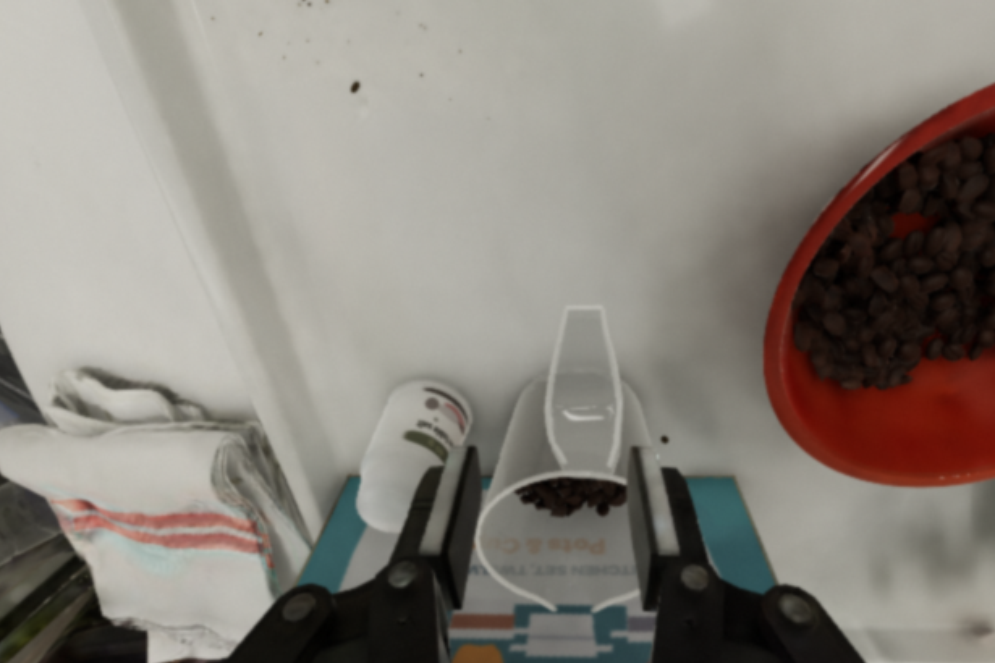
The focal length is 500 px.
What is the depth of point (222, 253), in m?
0.20
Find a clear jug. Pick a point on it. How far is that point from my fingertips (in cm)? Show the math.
Where the fingertips would meet: pixel (553, 465), depth ≈ 14.6 cm
Clear jug: pixel (560, 440), depth ≈ 16.8 cm
Ahead = object depth - fingertip depth = 16.8 - 14.6 = 2.2 cm
Right of the fingertips ≈ 0.2 cm
Down from the fingertips ≈ -0.3 cm
Straight-line distance = √(ahead² + right² + down²) = √(2.2² + 0.2² + (-0.3)²) = 2.2 cm
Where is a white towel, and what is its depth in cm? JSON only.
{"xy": [144, 495], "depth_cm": 26.0}
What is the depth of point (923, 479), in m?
0.22
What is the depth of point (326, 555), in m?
0.25
